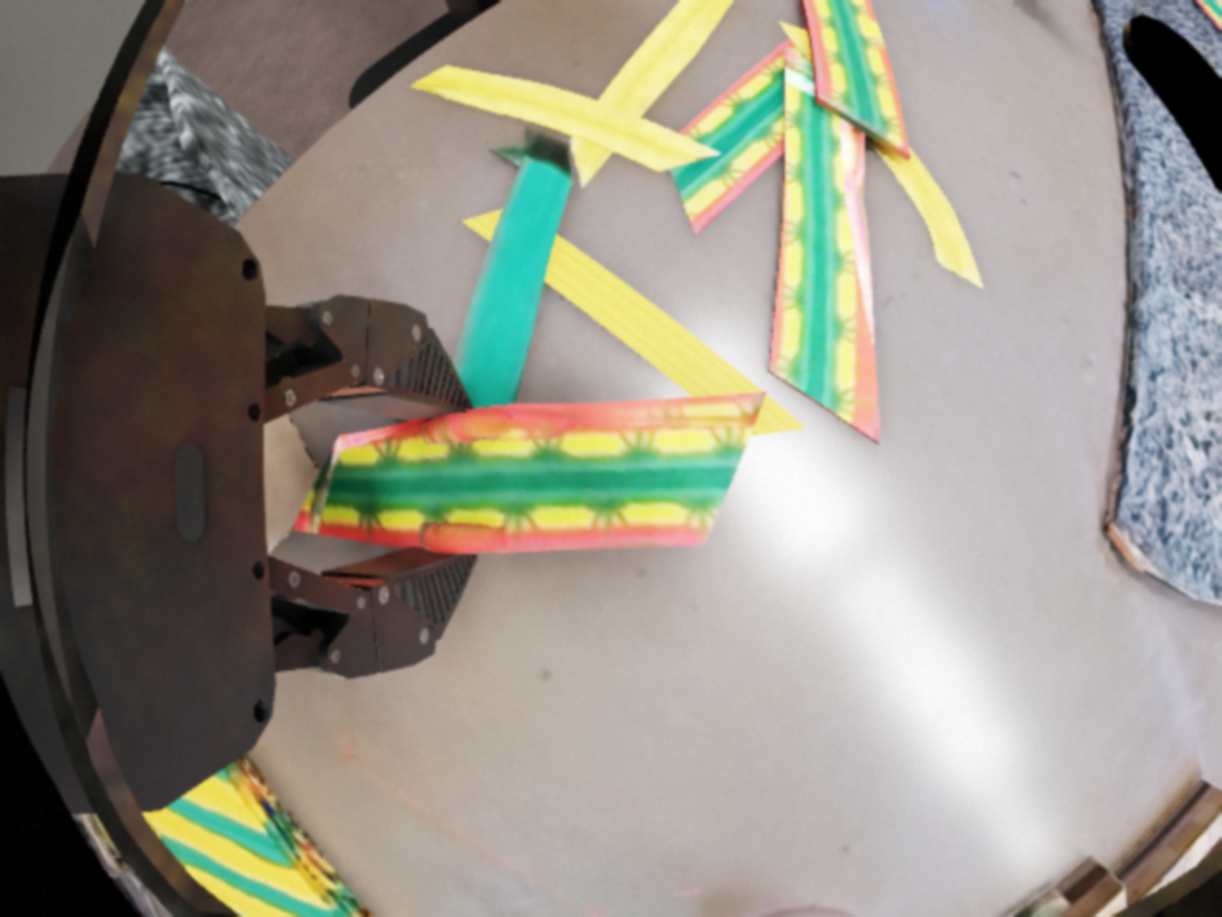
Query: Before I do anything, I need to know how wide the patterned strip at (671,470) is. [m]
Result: 0.053
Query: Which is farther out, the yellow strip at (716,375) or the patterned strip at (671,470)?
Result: yellow strip
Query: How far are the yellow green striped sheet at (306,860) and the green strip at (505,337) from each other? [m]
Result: 0.336
